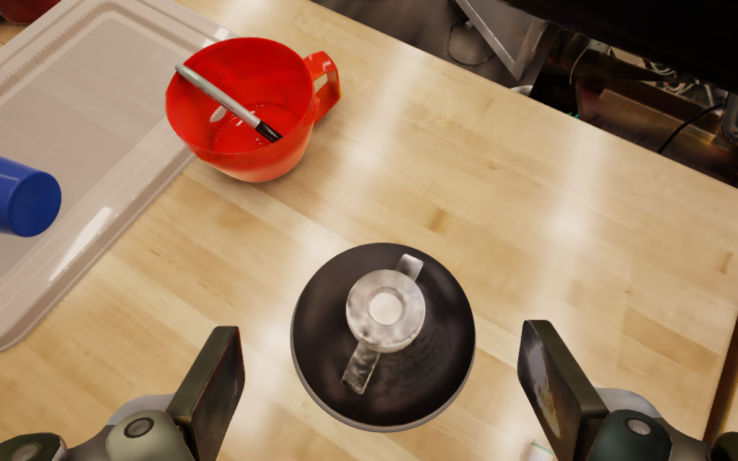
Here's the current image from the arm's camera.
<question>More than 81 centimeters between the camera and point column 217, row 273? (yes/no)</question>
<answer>No.</answer>
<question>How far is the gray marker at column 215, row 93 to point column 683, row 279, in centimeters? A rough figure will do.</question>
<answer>approx 48 centimeters</answer>
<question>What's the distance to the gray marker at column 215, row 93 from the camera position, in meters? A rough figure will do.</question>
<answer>About 0.41 meters from the camera.</answer>
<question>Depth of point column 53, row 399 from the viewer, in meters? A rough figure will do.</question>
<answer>0.37 meters, roughly.</answer>
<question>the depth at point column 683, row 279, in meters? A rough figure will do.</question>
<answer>Around 0.41 meters.</answer>
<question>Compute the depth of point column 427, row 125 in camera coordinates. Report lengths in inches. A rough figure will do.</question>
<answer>Estimated at 19 inches.</answer>
